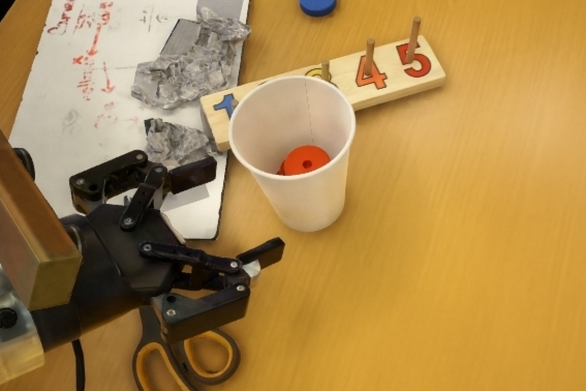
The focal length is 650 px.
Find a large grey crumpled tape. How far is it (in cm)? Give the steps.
Location: (199, 77)
Edges: (154, 106), (241, 21)
Span in the image = √((241 − 154)² + (106 − 21)²) = 122 px
Real span ≈ 11.1 cm
Distance from the camera = focal length × real span ÷ span in the image = 650 × 11.1 ÷ 122 = 59.1 cm
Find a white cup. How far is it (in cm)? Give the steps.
Location: (298, 101)
Edges: (260, 84), (344, 200)
Span in the image = √((344 − 260)² + (200 − 84)²) = 143 px
Real span ≈ 11.1 cm
Distance from the camera = focal length × real span ÷ span in the image = 650 × 11.1 ÷ 143 = 50.5 cm
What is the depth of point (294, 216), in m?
0.511
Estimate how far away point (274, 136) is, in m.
0.514
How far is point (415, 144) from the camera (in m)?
0.573
